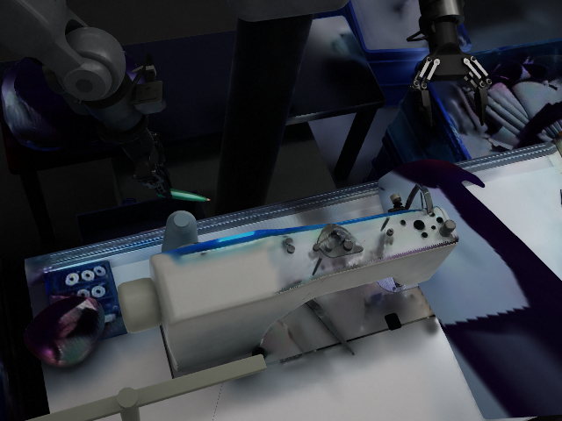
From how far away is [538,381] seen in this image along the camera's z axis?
113.8 centimetres

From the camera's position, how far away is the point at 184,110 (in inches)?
67.47

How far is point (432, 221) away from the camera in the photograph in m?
1.01

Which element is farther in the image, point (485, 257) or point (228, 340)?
point (485, 257)

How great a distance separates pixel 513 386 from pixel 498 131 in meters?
0.78

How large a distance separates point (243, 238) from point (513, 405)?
54.0 centimetres

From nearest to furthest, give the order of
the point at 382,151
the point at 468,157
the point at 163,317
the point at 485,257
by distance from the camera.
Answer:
the point at 163,317 → the point at 485,257 → the point at 468,157 → the point at 382,151

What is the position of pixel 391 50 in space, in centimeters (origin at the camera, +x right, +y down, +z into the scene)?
(34.1, -49.6, 208.4)

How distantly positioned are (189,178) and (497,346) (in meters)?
0.93

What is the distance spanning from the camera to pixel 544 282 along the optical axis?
1.24 m

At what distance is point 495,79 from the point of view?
5.798ft

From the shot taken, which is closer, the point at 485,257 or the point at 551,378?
the point at 551,378

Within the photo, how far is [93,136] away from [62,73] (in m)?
0.72

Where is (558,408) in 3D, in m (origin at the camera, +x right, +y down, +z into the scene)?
(0.460, 0.329, 1.119)

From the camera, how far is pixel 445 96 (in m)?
1.73

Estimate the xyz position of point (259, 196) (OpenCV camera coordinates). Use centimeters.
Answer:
(-5.1, -3.4, 160.3)

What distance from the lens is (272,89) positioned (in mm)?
1256

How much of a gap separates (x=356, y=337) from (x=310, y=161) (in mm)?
816

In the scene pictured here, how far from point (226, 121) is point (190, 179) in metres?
0.41

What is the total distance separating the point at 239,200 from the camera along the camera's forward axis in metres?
1.60

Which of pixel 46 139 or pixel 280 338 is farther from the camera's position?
pixel 46 139

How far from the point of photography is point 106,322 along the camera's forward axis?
1.08 metres

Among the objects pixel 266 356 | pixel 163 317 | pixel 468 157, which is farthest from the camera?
pixel 468 157
